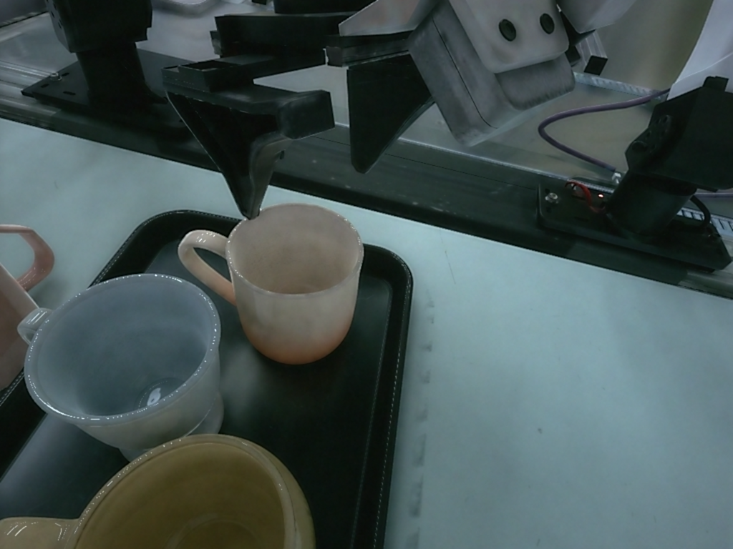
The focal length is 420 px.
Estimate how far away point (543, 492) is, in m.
0.279
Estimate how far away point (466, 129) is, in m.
0.133
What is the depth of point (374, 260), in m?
0.379
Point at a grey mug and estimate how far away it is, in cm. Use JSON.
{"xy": [162, 332], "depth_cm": 26.4}
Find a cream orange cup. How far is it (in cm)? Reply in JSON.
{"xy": [295, 289], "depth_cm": 35.0}
